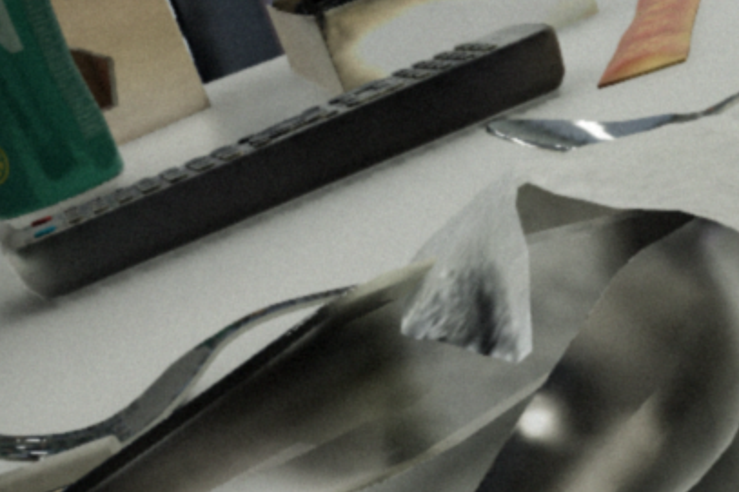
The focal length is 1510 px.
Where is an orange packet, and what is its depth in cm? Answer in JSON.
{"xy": [669, 4], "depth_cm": 61.8}
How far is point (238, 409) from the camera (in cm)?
22.5
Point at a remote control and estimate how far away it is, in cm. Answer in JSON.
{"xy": [242, 195], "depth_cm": 50.2}
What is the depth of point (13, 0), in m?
0.647
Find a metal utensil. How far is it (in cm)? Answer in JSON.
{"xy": [147, 416], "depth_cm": 32.0}
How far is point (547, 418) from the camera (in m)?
0.175
